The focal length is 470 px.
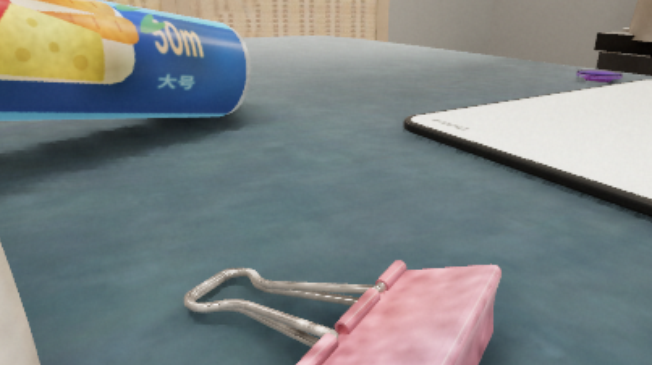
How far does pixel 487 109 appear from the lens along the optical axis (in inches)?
9.04

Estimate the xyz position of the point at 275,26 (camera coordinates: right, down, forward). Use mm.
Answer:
(-116, -371, 1124)

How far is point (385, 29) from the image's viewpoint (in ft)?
3.826

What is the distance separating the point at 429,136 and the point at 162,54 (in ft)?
0.364

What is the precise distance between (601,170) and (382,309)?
0.360 ft

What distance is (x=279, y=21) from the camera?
1.121 meters

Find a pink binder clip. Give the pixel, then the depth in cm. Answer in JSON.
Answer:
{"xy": [405, 343], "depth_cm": 6.2}

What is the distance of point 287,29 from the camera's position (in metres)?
1.131

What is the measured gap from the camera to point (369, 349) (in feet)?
0.209

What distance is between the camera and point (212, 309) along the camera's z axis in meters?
0.085

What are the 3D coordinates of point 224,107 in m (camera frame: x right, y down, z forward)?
(-0.047, -0.035, 0.221)

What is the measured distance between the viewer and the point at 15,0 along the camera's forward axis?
148 mm

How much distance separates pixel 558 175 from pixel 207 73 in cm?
14.3

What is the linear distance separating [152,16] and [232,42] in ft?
0.120

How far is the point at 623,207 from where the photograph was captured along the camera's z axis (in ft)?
0.423
